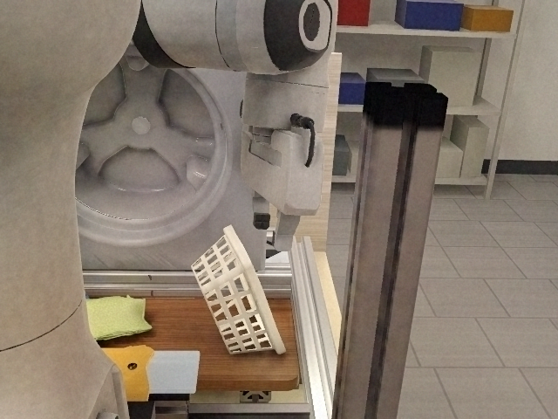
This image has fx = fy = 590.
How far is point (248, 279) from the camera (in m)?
0.660
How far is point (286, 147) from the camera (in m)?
0.544
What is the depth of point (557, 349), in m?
2.183
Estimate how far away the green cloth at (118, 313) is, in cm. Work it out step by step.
Real size ~ 5.3 cm
Edges: (116, 296), (122, 336)
Apparent size = sqrt((122 - 116)**2 + (336 - 296)**2) = 40 px
Distance from the camera = focal length * real size / apparent size = 590 * 5.3 / 40 = 78.2 cm
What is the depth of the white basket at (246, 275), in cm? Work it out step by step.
Real size ~ 14.0 cm
Edges: (212, 245), (259, 350)
Apparent size = sqrt((259 - 212)**2 + (350 - 245)**2) = 115 px
Distance from the camera = focal length * real size / apparent size = 590 * 14.0 / 115 = 71.8 cm
